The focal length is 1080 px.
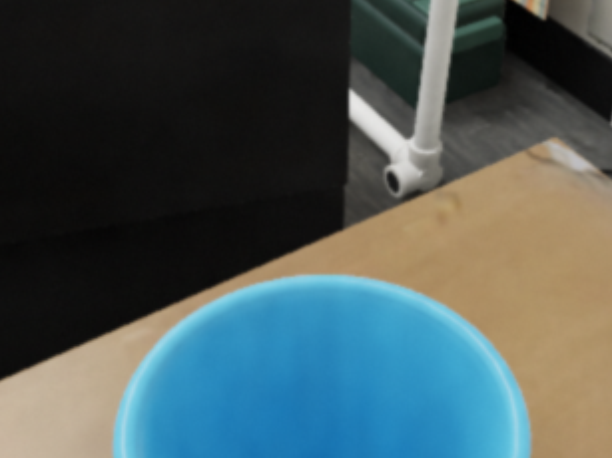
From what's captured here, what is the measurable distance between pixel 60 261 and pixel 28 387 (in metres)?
0.451

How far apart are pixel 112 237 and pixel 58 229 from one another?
0.041m

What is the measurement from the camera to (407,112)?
1.613 metres

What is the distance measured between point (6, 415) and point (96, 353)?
0.099ft

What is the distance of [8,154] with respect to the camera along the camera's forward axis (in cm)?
67.4

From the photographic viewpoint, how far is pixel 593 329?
322mm

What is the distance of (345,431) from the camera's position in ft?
0.830

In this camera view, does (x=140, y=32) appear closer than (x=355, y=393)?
No

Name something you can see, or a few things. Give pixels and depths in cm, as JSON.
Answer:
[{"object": "small blue cup", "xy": [264, 451], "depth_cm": 25.3}]

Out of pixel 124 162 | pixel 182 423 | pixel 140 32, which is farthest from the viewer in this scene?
pixel 124 162

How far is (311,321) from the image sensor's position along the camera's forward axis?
0.233m

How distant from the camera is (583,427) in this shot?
295mm

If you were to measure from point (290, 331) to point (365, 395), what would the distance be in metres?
0.025

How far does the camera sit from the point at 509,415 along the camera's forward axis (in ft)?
0.664

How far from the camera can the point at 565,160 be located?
0.383 metres

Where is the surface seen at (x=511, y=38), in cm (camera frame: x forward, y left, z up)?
(172.3, -33.4, 31.0)

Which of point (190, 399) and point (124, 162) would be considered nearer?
point (190, 399)

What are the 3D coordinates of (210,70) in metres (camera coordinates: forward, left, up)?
(0.670, 0.059, 0.099)
